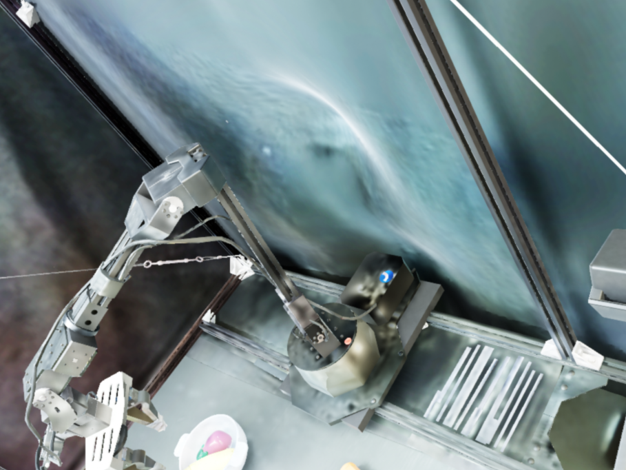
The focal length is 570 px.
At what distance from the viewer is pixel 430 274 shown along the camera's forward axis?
1.04 m

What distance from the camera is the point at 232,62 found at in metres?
0.75

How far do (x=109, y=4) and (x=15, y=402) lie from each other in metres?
0.71

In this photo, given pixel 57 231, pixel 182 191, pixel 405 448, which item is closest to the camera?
pixel 182 191

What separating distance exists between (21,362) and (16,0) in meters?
0.63

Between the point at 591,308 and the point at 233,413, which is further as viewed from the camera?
the point at 233,413

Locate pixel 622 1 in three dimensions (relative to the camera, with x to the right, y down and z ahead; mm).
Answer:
(241, -182, 442)

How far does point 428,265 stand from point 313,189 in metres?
0.25

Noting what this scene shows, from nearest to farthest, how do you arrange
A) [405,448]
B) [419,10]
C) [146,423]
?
[419,10] → [405,448] → [146,423]

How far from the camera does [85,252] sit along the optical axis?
3.506 feet

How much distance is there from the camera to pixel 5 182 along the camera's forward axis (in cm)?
96.0

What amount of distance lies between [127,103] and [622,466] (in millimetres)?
906

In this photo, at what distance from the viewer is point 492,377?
0.82 metres

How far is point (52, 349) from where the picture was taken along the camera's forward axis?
0.69 meters

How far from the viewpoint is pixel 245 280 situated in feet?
4.24

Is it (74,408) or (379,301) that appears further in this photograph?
(379,301)

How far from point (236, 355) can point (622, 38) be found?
878mm

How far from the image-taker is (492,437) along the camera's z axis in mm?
760

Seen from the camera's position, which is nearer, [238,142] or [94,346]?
[94,346]

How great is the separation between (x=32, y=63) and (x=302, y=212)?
20.98 inches

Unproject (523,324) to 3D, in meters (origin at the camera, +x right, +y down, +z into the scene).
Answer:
(0.330, 0.141, 0.893)

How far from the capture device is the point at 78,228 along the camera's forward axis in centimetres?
105.4

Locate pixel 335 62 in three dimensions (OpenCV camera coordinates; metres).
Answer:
(0.024, -0.179, 0.584)
